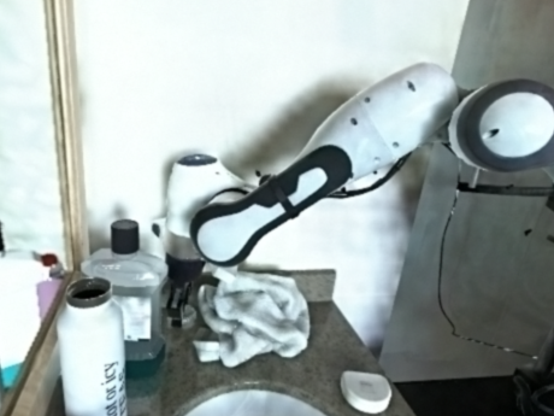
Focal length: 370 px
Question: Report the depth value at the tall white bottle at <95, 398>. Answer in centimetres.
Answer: approx. 43.0 cm

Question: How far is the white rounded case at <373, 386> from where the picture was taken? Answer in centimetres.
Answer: approx. 64.4 cm

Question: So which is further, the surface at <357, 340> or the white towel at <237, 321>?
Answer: the surface at <357, 340>

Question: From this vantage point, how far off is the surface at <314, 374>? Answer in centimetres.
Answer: approx. 68.6 cm

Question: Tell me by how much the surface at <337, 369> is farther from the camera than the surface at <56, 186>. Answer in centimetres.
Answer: approx. 17.9 cm

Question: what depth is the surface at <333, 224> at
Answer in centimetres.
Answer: approx. 87.0 cm

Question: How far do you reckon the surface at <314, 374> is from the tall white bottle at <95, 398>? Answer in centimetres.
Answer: approx. 38.8 cm

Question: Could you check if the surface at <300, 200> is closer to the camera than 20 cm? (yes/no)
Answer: no

